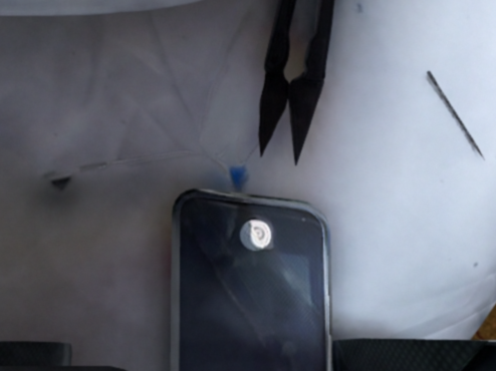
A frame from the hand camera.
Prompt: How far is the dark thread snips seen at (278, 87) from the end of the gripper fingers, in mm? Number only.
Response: 121

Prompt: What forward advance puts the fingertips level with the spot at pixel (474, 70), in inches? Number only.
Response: 0.4

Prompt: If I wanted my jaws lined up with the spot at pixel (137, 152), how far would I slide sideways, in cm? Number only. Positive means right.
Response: -3.7

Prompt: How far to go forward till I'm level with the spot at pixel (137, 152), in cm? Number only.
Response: 3.1

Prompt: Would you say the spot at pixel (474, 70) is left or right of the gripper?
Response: right

